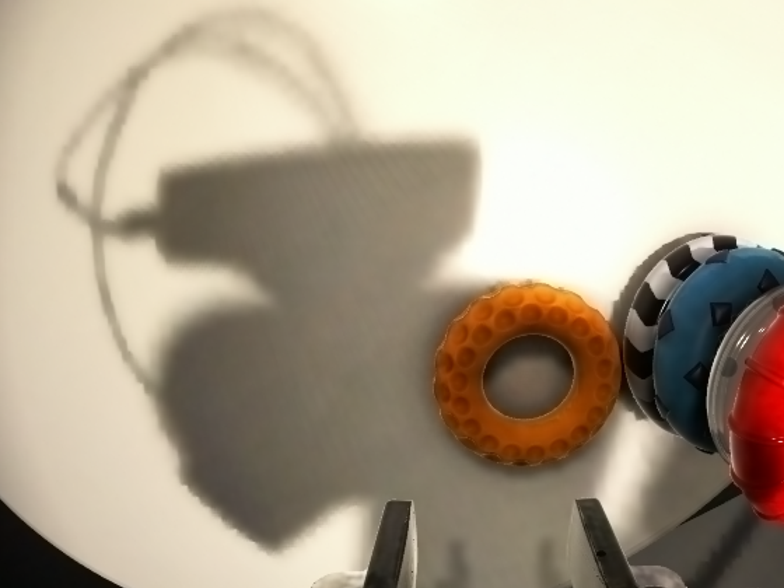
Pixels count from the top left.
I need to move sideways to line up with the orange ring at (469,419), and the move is 0.4cm left.
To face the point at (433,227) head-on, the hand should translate 2.1cm left and 7.6cm up.
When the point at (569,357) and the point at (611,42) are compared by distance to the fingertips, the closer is the point at (569,357).
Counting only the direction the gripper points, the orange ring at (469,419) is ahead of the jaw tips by 8.4cm.
